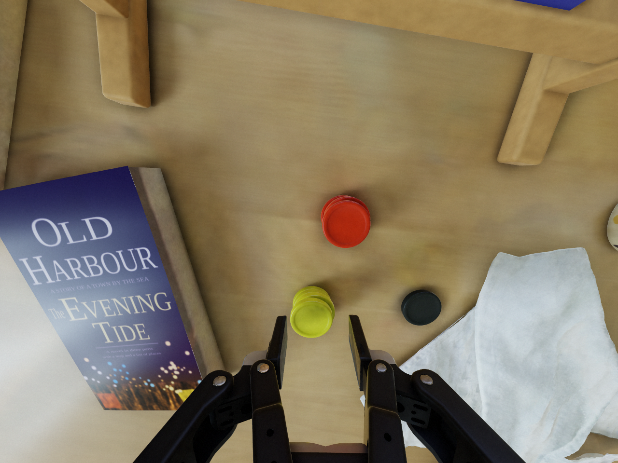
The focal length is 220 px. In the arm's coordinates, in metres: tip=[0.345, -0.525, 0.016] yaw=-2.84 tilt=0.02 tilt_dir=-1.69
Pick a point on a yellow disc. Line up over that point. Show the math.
Yellow disc: at (316, 311)
Going straight down, the gripper lands at: (317, 316)
Gap right in the picture ≈ -0.001 m
Gap up in the picture ≈ 0.004 m
Picture right, in the arm's axes = (cos(yaw), sin(yaw)) = (cos(-2.84), sin(-2.84)) = (-0.955, -0.297)
Picture up, in the arm's axes = (-sin(yaw), cos(yaw)) = (0.297, -0.955)
Move = gap right · picture right + gap up · picture up = -0.001 · (-0.955, -0.297) + 0.004 · (0.297, -0.955) = (0.002, -0.004) m
New position = tip + move = (0.345, -0.525) + (0.002, -0.004) = (0.347, -0.529) m
Distance to move = √(0.002² + (-0.004)²) = 0.004 m
Lined up before moving (within 0.02 m)? 0.004 < 0.02, so yes
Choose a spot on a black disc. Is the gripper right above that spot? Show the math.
Black disc: at (415, 306)
Going straight down, the gripper lands at: (317, 316)
Gap right in the picture ≈ 0.082 m
Gap up in the picture ≈ -0.003 m
Picture right, in the arm's axes = (cos(yaw), sin(yaw)) = (cos(-2.84), sin(-2.84)) = (-0.955, -0.297)
Picture up, in the arm's axes = (-sin(yaw), cos(yaw)) = (0.297, -0.955)
Move = gap right · picture right + gap up · picture up = 0.082 · (-0.955, -0.297) + (-0.003) · (0.297, -0.955) = (-0.079, -0.021) m
New position = tip + move = (0.345, -0.525) + (-0.079, -0.021) = (0.266, -0.546) m
Distance to move = √((-0.079)² + (-0.021)²) = 0.082 m
Lined up (within 0.02 m)? 0.082 ≥ 0.02, so no
